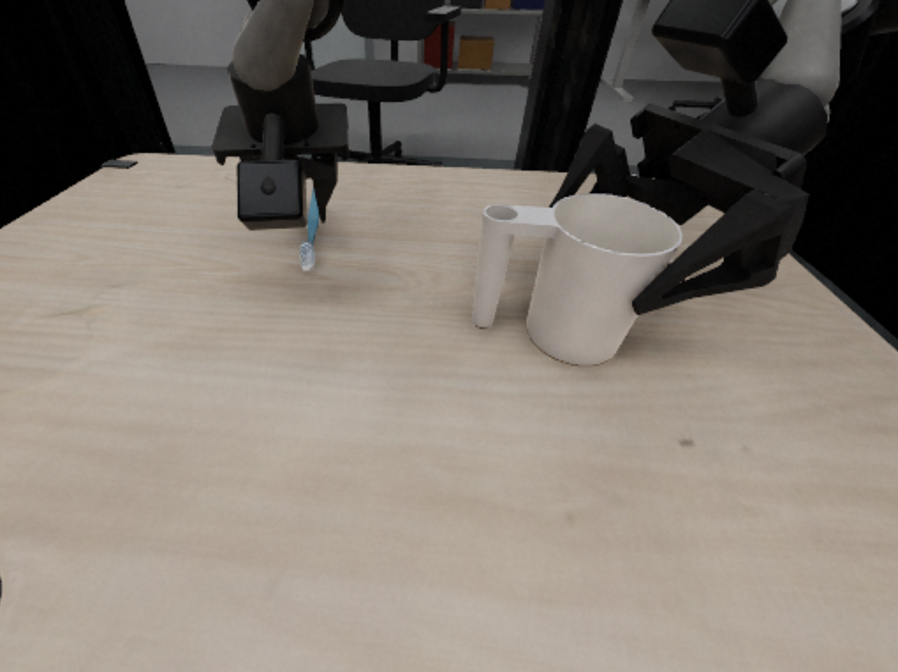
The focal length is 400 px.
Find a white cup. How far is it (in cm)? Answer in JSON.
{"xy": [583, 245], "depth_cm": 22.2}
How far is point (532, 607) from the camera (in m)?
0.176
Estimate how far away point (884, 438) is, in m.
0.240
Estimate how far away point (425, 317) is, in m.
0.316
